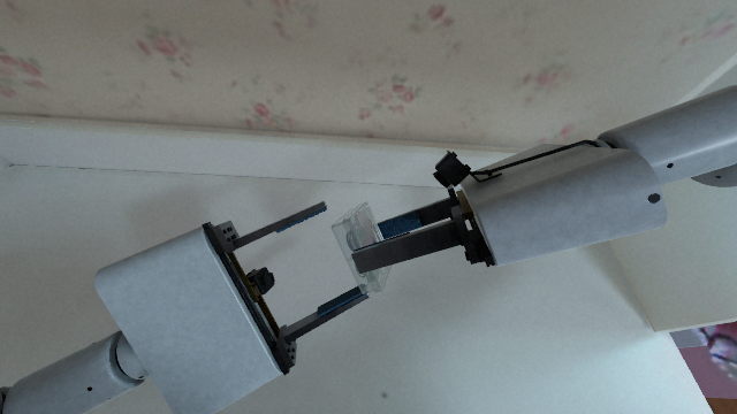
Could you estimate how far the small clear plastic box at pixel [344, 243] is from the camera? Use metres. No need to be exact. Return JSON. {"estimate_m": 0.25}
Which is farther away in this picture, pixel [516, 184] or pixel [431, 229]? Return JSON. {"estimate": "pixel [431, 229]"}
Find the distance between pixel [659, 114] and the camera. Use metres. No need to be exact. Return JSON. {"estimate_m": 0.19}
